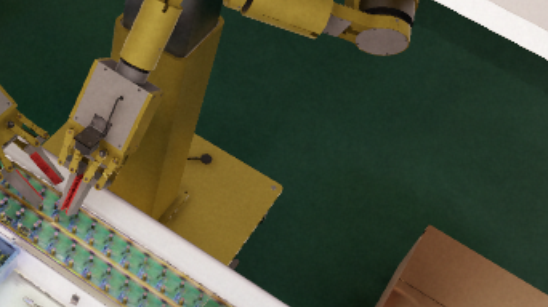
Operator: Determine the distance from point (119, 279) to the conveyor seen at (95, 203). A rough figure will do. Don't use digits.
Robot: Thirteen centimetres.
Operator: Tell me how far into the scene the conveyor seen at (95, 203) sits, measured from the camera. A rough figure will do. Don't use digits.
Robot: One hundred twelve centimetres.
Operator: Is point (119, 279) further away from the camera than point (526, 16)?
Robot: Yes.
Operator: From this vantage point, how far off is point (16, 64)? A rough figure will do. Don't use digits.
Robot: Two hundred twenty-three centimetres.
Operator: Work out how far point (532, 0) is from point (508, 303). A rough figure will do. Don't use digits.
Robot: One hundred fifty-nine centimetres.
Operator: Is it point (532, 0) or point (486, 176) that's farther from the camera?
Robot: Point (486, 176).
